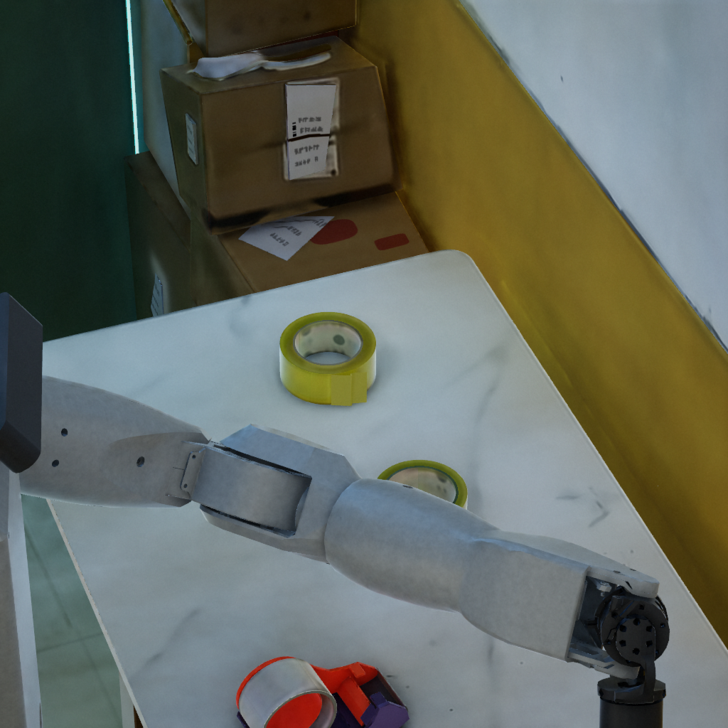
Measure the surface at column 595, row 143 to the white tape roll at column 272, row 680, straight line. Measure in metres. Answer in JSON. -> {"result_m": 0.76}
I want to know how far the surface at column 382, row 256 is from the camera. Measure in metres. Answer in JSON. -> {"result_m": 3.83}
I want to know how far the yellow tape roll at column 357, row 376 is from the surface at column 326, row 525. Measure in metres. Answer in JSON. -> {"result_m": 0.56}
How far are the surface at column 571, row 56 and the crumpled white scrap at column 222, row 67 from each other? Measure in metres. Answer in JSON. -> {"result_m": 0.69}
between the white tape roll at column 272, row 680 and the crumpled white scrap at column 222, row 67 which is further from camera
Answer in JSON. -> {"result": "crumpled white scrap"}
